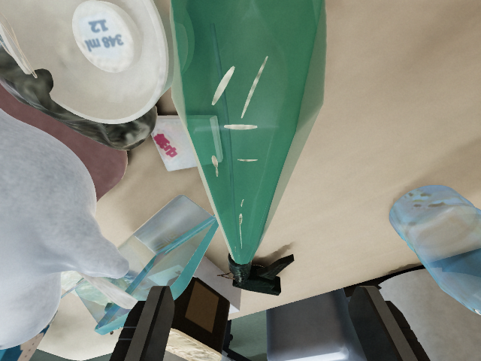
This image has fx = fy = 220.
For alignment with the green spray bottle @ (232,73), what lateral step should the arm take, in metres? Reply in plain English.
Around 0.014m to the left.
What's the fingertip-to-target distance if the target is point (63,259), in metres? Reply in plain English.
I estimate 0.118m.
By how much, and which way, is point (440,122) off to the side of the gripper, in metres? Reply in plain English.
From here, 0.153m to the right.
